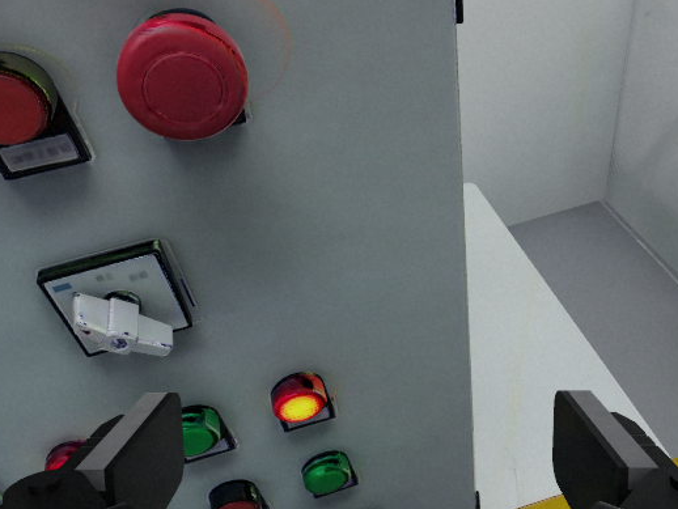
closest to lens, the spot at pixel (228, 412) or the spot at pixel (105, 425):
spot at pixel (105, 425)
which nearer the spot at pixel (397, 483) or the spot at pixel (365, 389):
spot at pixel (365, 389)
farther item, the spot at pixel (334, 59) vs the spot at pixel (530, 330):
spot at pixel (530, 330)
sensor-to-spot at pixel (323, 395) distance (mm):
350
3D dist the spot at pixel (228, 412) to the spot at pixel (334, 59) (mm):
213
